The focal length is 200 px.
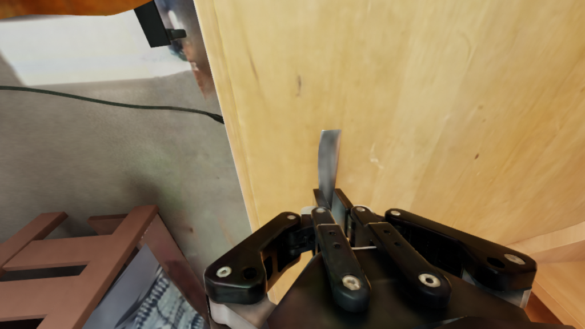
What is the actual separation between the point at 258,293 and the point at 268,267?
29 mm

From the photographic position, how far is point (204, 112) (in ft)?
2.879

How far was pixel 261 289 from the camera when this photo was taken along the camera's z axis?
0.235 feet

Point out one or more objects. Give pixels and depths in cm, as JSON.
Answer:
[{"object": "silver utensil", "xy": [329, 176], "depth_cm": 15.3}]

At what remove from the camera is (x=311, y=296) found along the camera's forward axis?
6.8 cm

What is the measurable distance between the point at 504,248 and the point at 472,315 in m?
0.044

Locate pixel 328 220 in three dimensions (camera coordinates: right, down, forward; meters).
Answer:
(0.020, 0.030, 0.110)

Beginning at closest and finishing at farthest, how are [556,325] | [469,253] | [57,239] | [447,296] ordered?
[556,325] < [447,296] < [469,253] < [57,239]

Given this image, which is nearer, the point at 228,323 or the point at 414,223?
the point at 228,323

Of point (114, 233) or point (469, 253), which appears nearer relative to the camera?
point (469, 253)

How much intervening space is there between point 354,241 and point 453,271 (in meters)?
0.048

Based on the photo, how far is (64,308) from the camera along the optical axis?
0.738 m

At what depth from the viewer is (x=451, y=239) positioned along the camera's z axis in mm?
94

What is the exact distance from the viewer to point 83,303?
29.43 inches

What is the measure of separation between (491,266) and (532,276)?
0.57 inches

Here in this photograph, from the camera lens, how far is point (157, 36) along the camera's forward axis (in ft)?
2.093

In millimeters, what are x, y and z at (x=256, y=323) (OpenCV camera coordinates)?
(-12, 51, 66)

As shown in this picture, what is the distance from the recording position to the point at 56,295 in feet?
2.572
